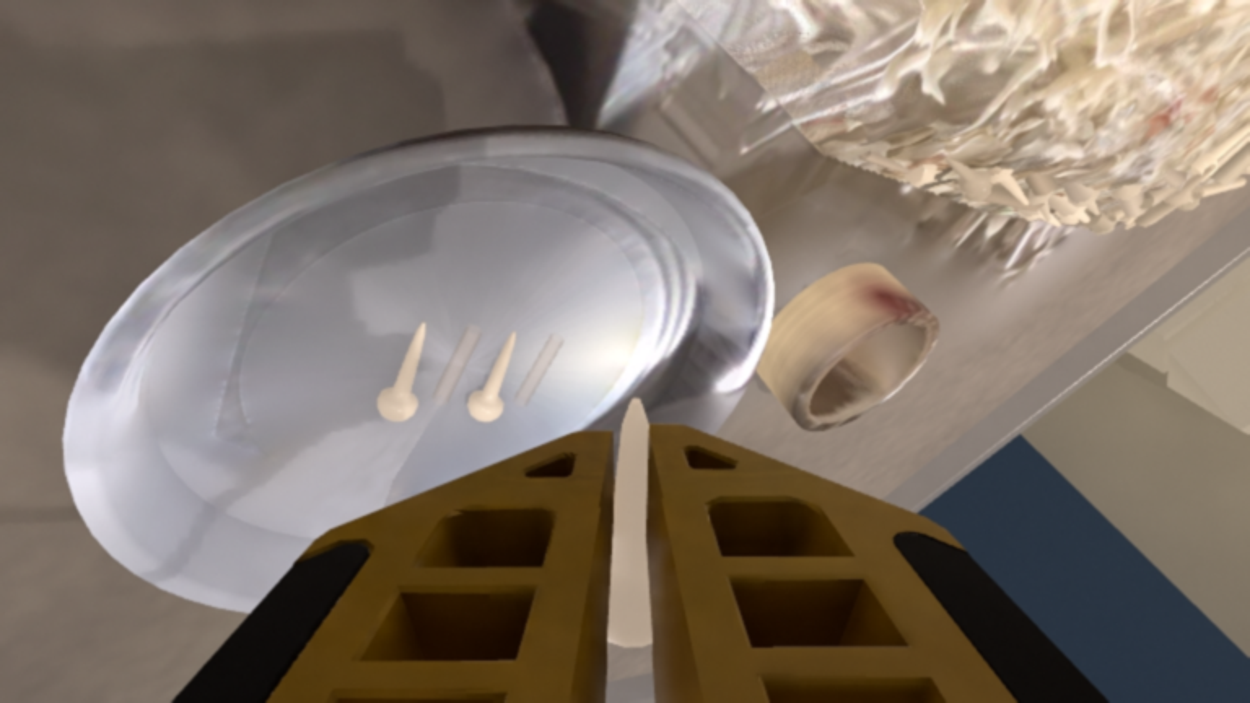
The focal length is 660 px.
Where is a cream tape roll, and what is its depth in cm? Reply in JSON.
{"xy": [873, 350], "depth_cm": 41.6}
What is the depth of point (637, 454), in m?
0.082
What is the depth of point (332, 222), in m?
0.205
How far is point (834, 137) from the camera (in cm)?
27.8
